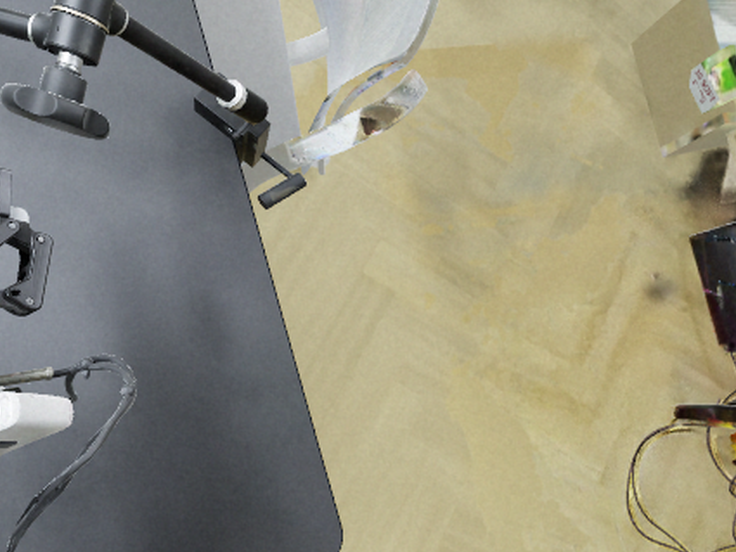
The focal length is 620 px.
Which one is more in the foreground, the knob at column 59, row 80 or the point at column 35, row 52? knob at column 59, row 80
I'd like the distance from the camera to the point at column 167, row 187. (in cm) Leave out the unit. 75.9
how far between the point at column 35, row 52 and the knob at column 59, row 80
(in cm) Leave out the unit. 27.1
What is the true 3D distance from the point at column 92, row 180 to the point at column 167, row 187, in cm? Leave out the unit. 7.3
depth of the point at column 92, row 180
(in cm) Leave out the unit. 74.3
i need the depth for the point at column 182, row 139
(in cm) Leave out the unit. 77.4
